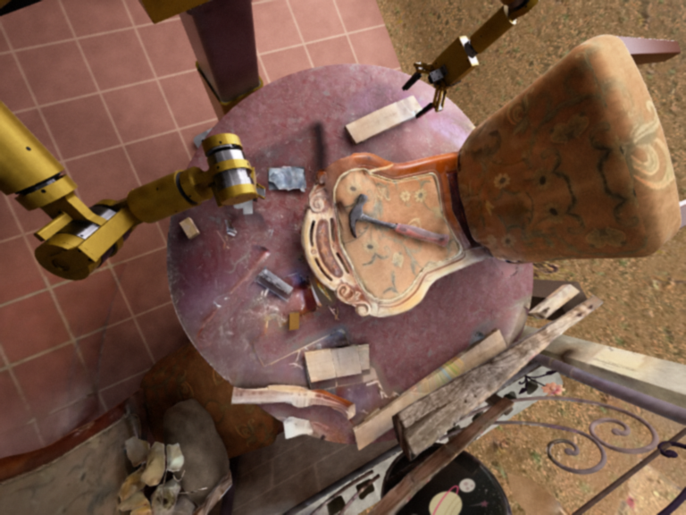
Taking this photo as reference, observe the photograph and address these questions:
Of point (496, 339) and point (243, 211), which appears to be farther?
point (496, 339)

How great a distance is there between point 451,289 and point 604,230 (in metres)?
0.470

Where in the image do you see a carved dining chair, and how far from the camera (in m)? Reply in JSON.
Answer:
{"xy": [575, 129], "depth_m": 0.662}

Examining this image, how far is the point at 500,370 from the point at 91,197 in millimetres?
2017

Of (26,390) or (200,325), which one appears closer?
(200,325)

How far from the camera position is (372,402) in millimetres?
980

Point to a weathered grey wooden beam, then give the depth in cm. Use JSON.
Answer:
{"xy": [445, 401], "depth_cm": 90.4}

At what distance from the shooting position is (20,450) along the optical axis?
140.7 centimetres

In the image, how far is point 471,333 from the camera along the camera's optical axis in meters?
1.069

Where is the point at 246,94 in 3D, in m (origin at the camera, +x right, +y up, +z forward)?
(-0.318, 0.536, 0.957)

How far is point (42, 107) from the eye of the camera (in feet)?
4.779

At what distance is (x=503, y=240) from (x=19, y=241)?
84.52 inches

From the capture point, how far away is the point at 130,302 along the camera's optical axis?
1523mm

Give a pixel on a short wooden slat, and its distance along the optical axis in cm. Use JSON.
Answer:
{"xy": [354, 357], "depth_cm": 94.8}

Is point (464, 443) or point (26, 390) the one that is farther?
point (26, 390)

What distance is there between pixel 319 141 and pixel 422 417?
916 millimetres

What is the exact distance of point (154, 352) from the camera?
5.063ft

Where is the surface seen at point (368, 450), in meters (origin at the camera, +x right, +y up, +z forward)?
(0.112, -0.847, 1.283)

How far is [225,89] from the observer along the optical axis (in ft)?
2.907

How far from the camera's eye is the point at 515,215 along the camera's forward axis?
840 millimetres
